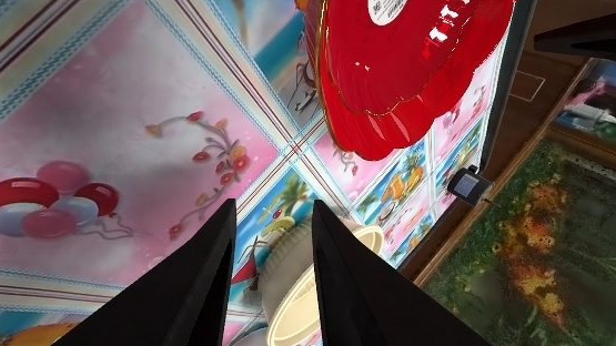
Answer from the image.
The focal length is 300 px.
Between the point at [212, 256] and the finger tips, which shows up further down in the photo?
the point at [212, 256]
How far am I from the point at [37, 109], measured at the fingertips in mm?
95
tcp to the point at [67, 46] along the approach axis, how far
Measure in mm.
23
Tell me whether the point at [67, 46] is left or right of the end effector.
left
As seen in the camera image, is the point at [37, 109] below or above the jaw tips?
above
